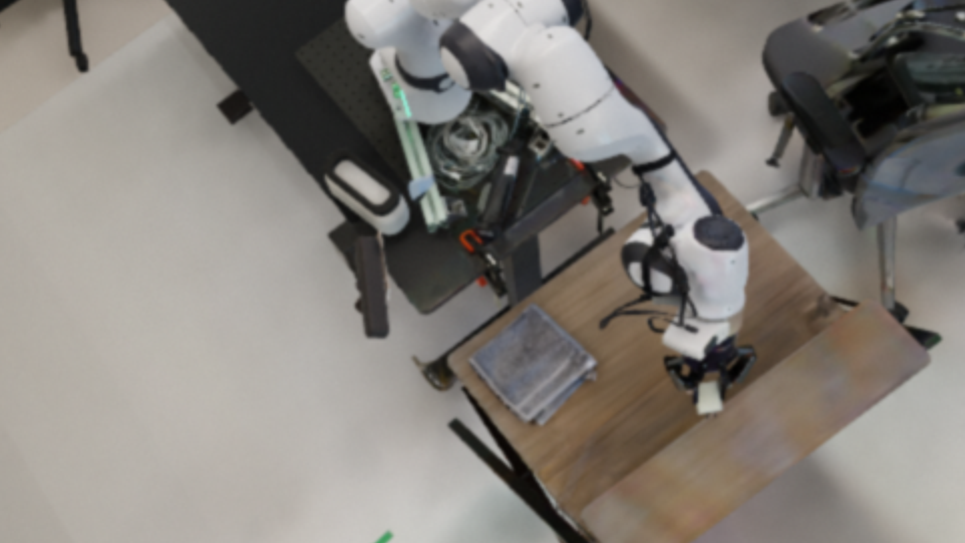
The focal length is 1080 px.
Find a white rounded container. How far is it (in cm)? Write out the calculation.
Location: (374, 195)
Endpoints: (325, 160), (407, 223)
Size in pixels = sqrt((407 - 325)**2 + (223 - 160)**2) = 103 px
Real size ~ 19.6 cm
Depth = focal length * real size / size in pixels = 1080 * 19.6 / 103 = 205.5 cm
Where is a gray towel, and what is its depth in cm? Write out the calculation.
Location: (532, 387)
Endpoints: (501, 328), (564, 400)
Size in pixels = sqrt((564 - 501)**2 + (400 - 328)**2) = 96 px
Real size ~ 17.8 cm
Depth = focal length * real size / size in pixels = 1080 * 17.8 / 96 = 200.2 cm
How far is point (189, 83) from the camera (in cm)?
317.8
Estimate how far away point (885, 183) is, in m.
2.163
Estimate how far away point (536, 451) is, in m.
1.970
